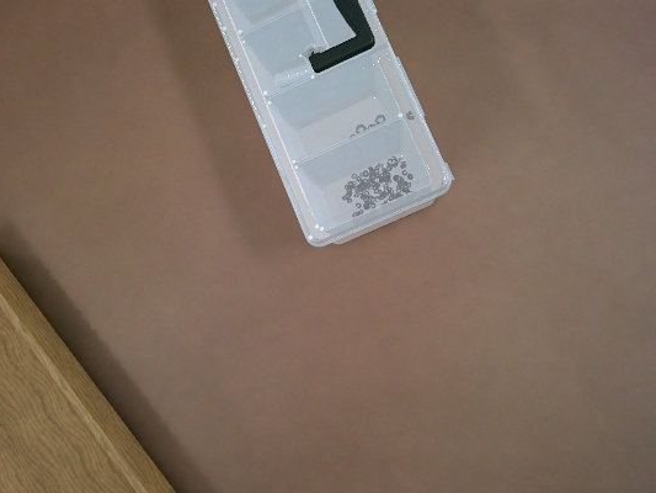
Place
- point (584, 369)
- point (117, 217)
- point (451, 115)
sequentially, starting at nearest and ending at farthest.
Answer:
point (584, 369), point (451, 115), point (117, 217)

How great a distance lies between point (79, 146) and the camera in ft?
2.004

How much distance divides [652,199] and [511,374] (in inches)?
7.29

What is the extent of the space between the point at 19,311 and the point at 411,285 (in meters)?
0.352

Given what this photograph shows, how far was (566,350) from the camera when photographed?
523 millimetres

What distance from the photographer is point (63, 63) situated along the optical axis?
62.3 cm

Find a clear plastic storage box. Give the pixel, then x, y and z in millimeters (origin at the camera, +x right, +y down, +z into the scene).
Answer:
(339, 69), at (8, -127, 457)

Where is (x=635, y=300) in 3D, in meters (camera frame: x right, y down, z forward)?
(0.251, 0.044, 0.518)

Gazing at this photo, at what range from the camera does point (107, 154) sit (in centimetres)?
60.5

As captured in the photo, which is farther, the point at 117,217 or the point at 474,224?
the point at 117,217

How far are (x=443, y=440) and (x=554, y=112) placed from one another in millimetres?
293

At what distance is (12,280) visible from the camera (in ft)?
1.966

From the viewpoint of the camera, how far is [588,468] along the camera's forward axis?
51.1 centimetres

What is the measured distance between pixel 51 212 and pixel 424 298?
14.33 inches

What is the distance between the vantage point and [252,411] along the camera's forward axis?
0.558 m

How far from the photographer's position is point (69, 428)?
57.9 centimetres

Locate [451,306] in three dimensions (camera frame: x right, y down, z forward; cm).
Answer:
(10.5, 5.1, 54.1)

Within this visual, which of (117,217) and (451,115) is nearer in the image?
(451,115)
